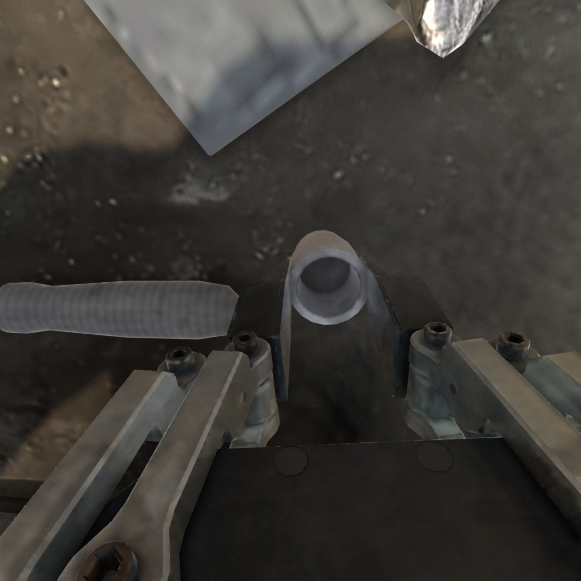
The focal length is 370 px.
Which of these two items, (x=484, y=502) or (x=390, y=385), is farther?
(x=390, y=385)

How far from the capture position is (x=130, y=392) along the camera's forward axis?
0.058m

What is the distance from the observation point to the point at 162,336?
0.200m

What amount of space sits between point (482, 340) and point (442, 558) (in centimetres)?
3.5

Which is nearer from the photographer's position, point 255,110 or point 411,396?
point 411,396

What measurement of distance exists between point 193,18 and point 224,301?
13.6cm

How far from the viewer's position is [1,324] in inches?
7.77

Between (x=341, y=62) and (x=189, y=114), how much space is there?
0.080 metres

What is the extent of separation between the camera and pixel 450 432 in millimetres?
75

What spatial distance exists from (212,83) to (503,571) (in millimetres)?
204

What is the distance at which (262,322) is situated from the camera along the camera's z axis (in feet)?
0.288

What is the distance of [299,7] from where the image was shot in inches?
6.73

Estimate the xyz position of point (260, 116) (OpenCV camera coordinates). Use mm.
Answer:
(-15, -88, 186)

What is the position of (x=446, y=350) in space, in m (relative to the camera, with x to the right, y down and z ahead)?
(0.027, 0.011, 0.065)

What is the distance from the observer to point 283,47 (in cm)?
17.6

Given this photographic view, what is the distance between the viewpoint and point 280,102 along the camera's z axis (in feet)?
0.603

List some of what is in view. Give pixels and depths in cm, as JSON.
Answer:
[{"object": "grey ratchet wrench", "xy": [116, 299], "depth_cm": 19.3}, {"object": "short grey hollow cylinder", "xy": [312, 281], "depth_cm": 14.4}]

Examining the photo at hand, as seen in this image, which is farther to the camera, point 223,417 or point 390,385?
point 390,385
